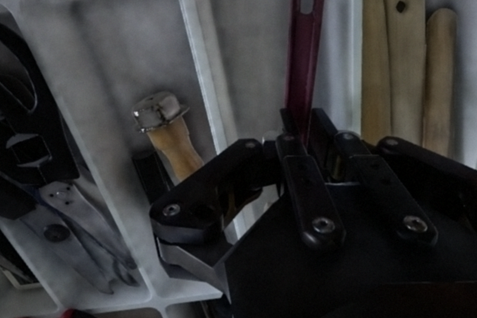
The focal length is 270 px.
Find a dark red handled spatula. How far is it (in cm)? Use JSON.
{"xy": [303, 86], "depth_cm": 16.9}
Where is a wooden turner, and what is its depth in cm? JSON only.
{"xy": [398, 28], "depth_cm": 18.9}
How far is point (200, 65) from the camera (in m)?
0.164
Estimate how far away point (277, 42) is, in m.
0.202
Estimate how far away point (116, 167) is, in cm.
21.6
